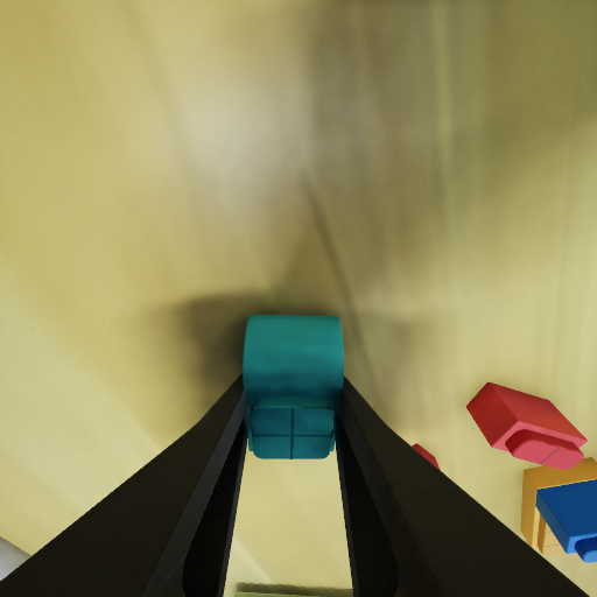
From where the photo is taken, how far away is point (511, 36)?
69mm

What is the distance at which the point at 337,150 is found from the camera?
0.08m

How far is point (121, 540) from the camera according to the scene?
42 millimetres

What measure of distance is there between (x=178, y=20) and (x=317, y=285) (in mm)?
75

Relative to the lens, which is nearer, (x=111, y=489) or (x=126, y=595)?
(x=126, y=595)

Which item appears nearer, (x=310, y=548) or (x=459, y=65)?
(x=459, y=65)

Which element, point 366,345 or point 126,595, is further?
point 366,345

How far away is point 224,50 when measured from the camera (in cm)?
7.0

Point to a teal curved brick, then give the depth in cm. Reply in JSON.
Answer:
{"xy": [301, 405], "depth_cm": 9.2}

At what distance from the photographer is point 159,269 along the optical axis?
0.317ft

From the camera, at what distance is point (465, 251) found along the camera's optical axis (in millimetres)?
94

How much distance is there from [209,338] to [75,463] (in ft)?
0.35

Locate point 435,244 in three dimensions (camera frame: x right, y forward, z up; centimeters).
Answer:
(4.3, 9.3, 1.7)

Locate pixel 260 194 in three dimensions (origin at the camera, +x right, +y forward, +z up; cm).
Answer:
(-1.1, 8.6, 3.0)

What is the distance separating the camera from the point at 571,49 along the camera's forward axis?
7.0 centimetres

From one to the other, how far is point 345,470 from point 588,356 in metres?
0.10

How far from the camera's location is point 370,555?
77 mm

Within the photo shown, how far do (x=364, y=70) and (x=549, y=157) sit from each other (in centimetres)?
5.6

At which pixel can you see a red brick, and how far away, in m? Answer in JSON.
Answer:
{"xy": [505, 413], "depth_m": 0.109}
